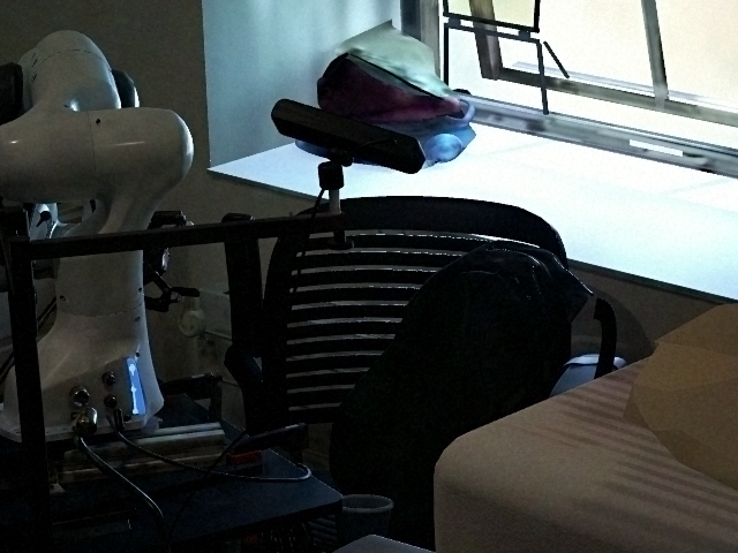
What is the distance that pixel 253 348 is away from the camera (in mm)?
4335

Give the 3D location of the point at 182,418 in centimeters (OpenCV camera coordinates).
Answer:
(-24.5, 18.8, 386.1)

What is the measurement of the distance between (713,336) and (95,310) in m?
1.184

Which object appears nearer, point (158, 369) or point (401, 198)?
point (401, 198)

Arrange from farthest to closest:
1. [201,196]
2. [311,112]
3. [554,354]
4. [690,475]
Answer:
[201,196] → [554,354] → [311,112] → [690,475]

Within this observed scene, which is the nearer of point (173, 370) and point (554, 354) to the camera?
point (554, 354)

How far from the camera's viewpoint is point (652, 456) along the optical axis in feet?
8.064

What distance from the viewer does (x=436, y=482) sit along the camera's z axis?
253.4cm

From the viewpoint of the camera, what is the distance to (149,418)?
12.638 feet

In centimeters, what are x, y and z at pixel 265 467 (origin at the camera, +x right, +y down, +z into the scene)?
(-13.1, 24.2, 372.0)

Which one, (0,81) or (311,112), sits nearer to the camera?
(311,112)

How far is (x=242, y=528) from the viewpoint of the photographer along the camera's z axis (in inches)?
139.41

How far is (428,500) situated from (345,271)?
1.286ft

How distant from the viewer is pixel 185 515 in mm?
3577

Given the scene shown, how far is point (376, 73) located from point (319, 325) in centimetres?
79.9

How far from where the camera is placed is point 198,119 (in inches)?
193.12

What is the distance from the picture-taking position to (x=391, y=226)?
430.7 cm

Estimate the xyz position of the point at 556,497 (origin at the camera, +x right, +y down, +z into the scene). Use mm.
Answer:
(155, 183, 2431)

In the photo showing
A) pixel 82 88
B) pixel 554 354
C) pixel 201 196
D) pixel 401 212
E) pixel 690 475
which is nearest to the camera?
pixel 690 475

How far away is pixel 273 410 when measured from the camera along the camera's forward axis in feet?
14.171

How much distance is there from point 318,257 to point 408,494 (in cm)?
38.9

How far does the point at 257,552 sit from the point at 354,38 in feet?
5.117

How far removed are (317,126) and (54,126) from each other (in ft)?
1.936
